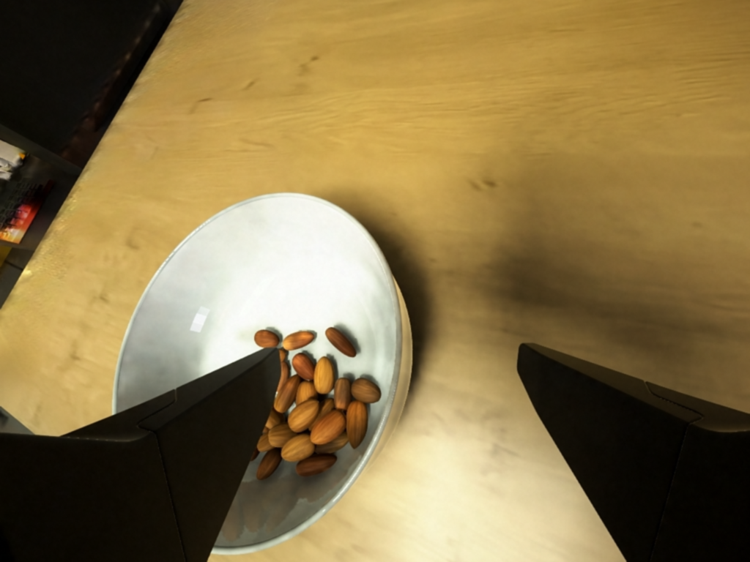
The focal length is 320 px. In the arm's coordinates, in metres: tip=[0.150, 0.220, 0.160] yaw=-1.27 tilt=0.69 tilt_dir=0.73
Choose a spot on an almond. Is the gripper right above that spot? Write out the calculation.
Almond: pixel (325, 386)
Spot straight below the gripper: (442, 376)
Offset right in the image ≈ -0.070 m
Offset up in the image ≈ -0.003 m
Image right, in the arm's axes = (cos(yaw), sin(yaw)) = (cos(-1.27), sin(-1.27)) = (0.296, -0.955)
Image up, in the arm's axes = (-sin(yaw), cos(yaw)) = (0.955, 0.296)
Move = offset right * image right + offset up * image up = -0.070 * (0.296, -0.955) + (-0.003) * (0.955, 0.296) = (-0.024, 0.066) m
Goal = tip + move = (0.150, 0.220) + (-0.024, 0.066) = (0.126, 0.286) m
Distance to move = sqrt((-0.024)^2 + 0.066^2) = 0.070 m
Lined up (within 0.02 m)? 0.070 >= 0.02, so no
